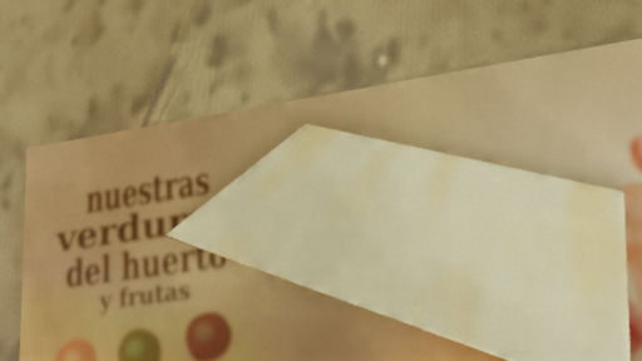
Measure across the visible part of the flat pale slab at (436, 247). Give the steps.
Actual size ≈ 13.1 cm
Opposite edges: (209, 199), (628, 288)
Size in pixels = √((628 − 209)² + (288 − 199)²) = 428 px
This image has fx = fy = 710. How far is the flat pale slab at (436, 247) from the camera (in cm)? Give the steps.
Depth = focal length × actual size ÷ size in pixels = 710 × 13.1 ÷ 428 = 21.7 cm
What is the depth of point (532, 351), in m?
0.198
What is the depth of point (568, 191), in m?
0.206
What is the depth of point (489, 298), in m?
0.205
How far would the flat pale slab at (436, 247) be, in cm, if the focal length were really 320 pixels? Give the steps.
Depth = focal length × actual size ÷ size in pixels = 320 × 13.1 ÷ 428 = 9.8 cm
